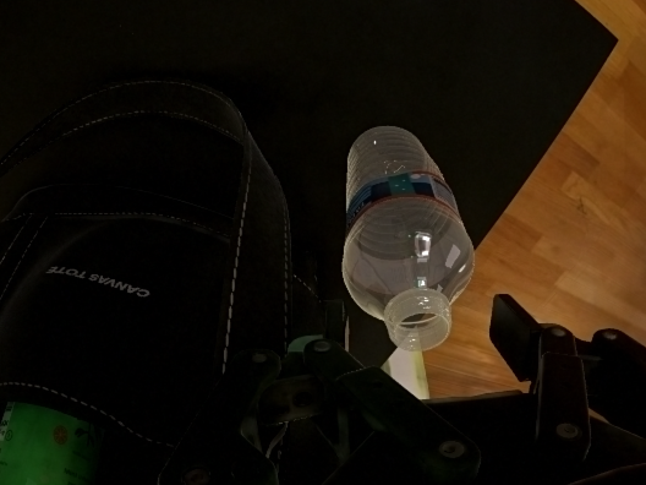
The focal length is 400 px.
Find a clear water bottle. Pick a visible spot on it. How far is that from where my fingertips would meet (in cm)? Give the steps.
Where the fingertips would meet: pixel (417, 313), depth ≈ 17.1 cm
Clear water bottle: pixel (401, 243), depth ≈ 17.3 cm
Ahead = object depth - fingertip depth = 17.3 - 17.1 = 0.2 cm
Right of the fingertips ≈ -0.7 cm
Down from the fingertips ≈ -3.0 cm
Straight-line distance = sqrt(ahead^2 + right^2 + down^2) = sqrt(0.2^2 + (-0.7)^2 + (-3.0)^2) = 3.1 cm
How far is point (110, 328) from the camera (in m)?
0.198
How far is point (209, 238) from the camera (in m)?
0.311
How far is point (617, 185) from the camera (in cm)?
82.5
